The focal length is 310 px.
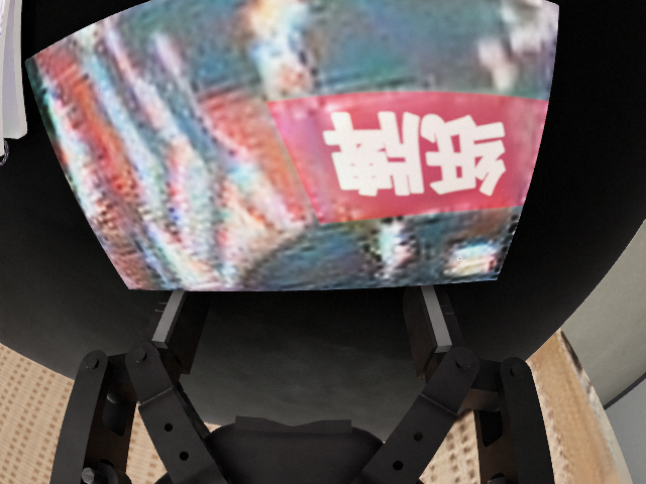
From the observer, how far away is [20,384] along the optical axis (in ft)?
1.216

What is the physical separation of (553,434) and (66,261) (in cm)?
35.3

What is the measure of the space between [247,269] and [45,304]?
6.95 inches

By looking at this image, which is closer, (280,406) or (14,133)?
(14,133)

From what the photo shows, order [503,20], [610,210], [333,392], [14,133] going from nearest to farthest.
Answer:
[503,20] < [14,133] < [610,210] < [333,392]

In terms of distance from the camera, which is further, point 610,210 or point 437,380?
point 610,210

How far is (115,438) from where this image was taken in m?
0.071

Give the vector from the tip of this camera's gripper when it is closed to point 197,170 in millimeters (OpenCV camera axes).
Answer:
(-26, -35, -52)

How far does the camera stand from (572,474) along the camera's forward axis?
5.10 inches

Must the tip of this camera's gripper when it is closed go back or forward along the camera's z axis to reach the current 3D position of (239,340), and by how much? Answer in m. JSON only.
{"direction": "forward", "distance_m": 0.027}

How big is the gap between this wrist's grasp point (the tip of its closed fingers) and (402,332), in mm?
62

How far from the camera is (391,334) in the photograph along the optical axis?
0.154 metres

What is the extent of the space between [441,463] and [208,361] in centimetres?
23.8

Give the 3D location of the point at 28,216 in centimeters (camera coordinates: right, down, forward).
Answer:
(-15.1, -1.3, 10.8)

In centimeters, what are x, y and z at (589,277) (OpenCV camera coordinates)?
(15.4, 2.1, 13.2)

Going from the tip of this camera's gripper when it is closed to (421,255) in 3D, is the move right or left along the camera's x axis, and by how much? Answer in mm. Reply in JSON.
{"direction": "right", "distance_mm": 40}

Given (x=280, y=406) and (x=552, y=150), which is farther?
(x=280, y=406)

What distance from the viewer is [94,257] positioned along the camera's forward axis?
12.4 cm

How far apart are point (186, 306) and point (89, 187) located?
0.055 metres

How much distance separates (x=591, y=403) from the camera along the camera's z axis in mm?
146

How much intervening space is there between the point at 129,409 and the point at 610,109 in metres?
0.215

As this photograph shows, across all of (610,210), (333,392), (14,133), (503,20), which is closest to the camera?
(503,20)

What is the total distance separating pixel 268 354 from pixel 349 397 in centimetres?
7.7

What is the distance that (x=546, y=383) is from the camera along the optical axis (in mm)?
194

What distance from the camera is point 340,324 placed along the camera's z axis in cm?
14.8

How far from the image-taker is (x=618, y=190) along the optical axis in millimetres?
98

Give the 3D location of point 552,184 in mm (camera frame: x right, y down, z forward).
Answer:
(92, -23, 99)
